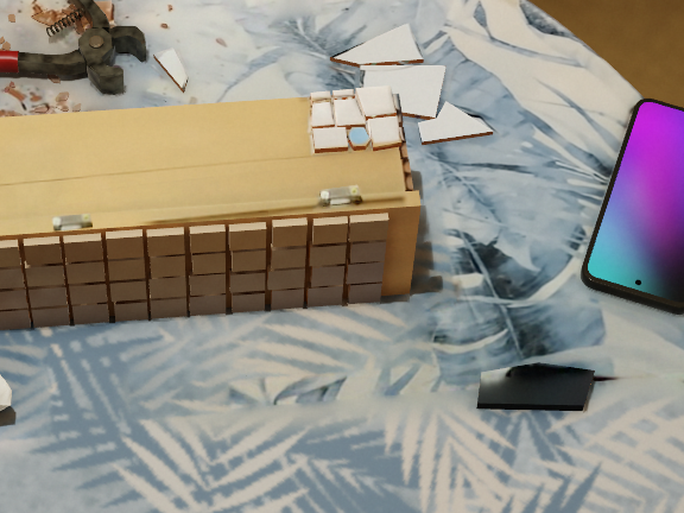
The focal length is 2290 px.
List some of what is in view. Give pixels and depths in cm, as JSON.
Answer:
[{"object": "phone", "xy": [682, 200], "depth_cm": 152.0}, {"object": "wooden box", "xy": [182, 181], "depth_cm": 140.1}, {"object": "red handled tile nippers", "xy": [90, 57], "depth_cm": 155.1}]

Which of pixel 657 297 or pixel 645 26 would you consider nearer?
pixel 657 297

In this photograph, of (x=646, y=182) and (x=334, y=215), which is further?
(x=646, y=182)

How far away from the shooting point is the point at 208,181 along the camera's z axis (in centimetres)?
140.1

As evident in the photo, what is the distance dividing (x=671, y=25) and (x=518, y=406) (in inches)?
45.71

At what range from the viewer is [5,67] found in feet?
5.088

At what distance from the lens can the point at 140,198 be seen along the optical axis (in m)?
1.393

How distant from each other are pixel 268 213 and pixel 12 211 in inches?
6.11

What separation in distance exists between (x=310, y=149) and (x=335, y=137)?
0.67 inches

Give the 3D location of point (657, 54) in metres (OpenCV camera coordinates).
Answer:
(0.344, -0.221, 2.501)

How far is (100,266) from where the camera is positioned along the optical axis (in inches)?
55.38

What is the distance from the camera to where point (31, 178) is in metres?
1.397

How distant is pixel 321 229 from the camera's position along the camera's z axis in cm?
139.8

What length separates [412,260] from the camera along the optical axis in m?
1.452

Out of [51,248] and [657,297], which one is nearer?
[51,248]

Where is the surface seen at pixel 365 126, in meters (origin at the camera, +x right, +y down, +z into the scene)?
(0.014, -0.081, 1.424)

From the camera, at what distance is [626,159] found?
1535 mm

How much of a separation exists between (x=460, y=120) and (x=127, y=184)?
0.267 meters
